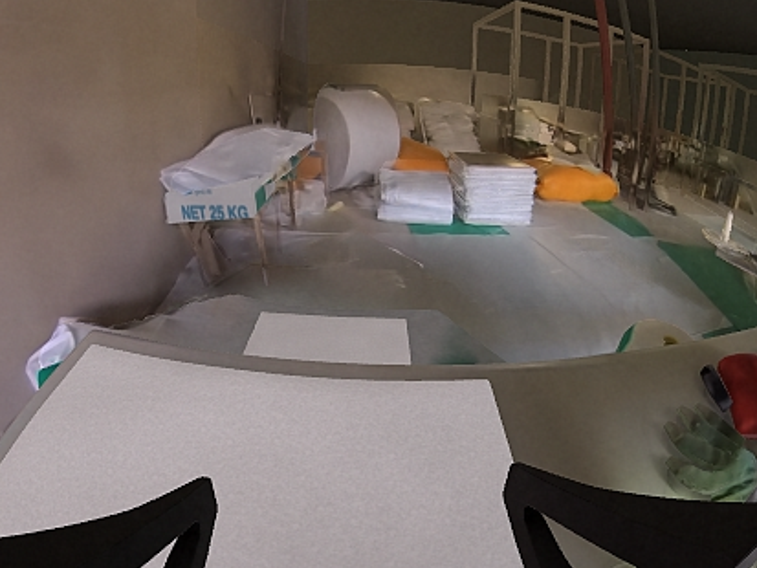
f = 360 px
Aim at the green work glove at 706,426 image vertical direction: Down
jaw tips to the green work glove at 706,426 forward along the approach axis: 9.3 centimetres
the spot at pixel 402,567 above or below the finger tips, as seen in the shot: Below
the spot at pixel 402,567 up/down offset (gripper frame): Down by 13.2 centimetres
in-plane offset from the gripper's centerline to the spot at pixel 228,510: Left by 8.5 centimetres, then down by 11.7 centimetres
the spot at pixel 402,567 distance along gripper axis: 6.4 centimetres
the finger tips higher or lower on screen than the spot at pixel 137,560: Higher
